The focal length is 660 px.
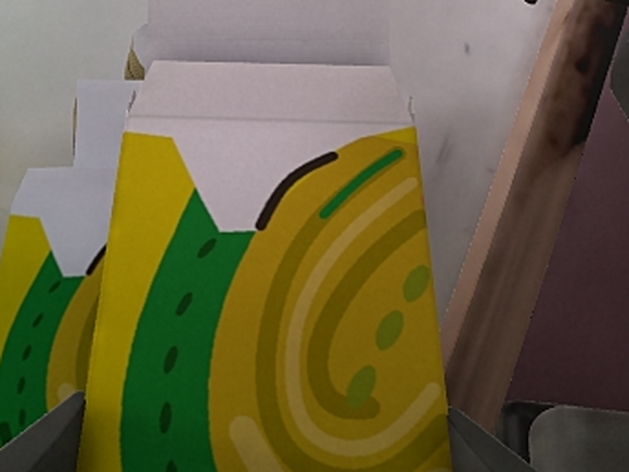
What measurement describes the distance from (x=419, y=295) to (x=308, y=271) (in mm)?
19

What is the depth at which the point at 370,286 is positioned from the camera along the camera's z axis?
114mm

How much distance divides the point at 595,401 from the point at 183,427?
0.99 metres

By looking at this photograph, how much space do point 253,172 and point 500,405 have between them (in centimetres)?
18.4

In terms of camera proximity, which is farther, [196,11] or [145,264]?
[196,11]

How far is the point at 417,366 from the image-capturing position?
109 millimetres

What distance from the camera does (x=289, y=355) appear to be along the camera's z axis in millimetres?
107

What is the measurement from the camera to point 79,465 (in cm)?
9.8

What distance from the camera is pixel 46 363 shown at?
0.571ft

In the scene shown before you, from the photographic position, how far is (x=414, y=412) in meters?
0.11

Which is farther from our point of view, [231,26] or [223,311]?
[231,26]

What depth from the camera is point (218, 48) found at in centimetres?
14.0

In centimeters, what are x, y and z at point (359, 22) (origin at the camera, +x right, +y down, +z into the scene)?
(0.9, -4.6, 14.2)

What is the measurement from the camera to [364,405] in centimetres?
10.6

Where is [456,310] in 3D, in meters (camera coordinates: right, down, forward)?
(0.057, 0.030, 0.290)

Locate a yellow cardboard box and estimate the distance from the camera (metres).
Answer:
[282,227], 0.116 metres
